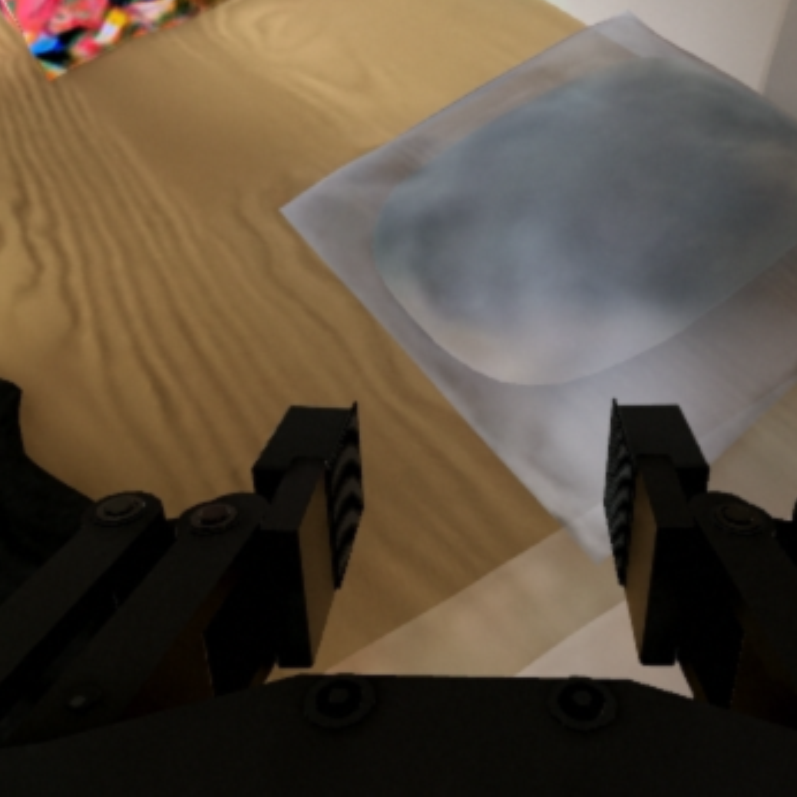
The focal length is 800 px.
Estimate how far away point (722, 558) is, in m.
0.074
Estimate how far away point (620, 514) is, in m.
0.097
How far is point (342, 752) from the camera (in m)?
0.051
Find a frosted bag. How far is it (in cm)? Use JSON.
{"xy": [609, 277], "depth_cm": 31.1}
